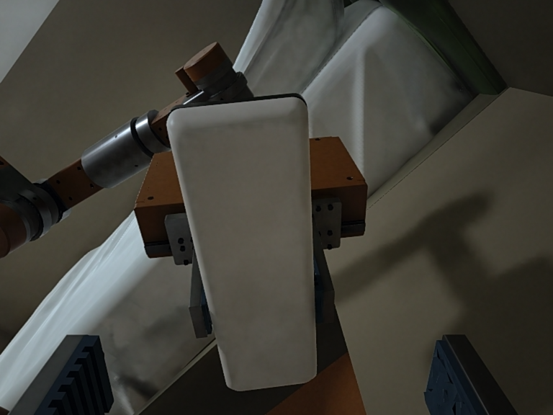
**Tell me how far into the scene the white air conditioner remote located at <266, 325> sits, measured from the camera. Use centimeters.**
approximately 20.2 cm

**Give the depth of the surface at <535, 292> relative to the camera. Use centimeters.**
approximately 34.3 cm

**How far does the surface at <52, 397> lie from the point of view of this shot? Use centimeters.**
approximately 8.7 cm

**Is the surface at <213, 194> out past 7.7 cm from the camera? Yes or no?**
yes

